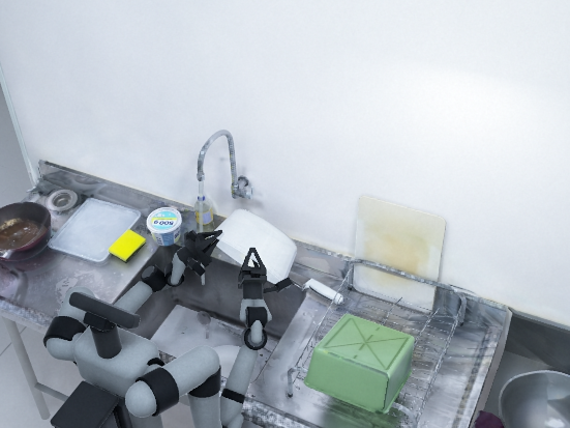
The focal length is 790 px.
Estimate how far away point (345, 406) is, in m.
2.18
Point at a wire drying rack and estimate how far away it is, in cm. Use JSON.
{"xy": [298, 369], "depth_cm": 211.8}
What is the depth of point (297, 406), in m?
2.19
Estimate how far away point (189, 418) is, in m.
3.23
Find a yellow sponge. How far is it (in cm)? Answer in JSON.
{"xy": [122, 253], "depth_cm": 266.7}
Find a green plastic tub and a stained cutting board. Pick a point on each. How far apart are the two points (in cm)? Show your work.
Green plastic tub: pixel (349, 366), depth ~ 197.3 cm
Stained cutting board: pixel (419, 245), depth ~ 228.6 cm
Difference in the image plane ~ 37.0 cm
Depth difference = 228.6 - 197.3 = 31.3 cm
Total distance = sqrt(difference in the image plane**2 + depth difference**2) = sqrt(37.0**2 + 31.3**2) = 48.5 cm
